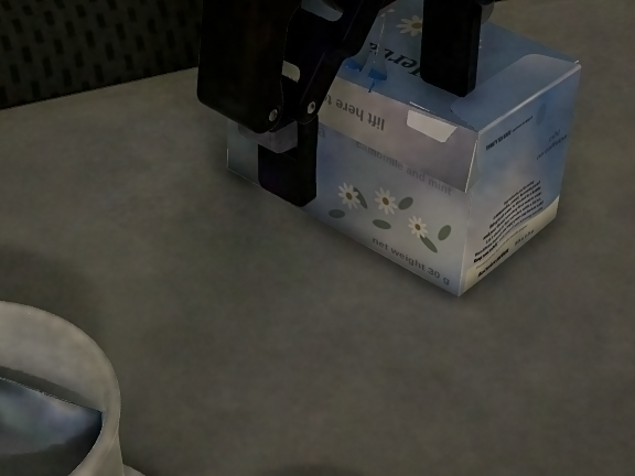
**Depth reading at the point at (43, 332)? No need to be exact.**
0.45 m

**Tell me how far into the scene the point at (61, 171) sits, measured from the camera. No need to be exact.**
0.67 m

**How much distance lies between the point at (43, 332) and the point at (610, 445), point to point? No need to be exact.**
0.22 m

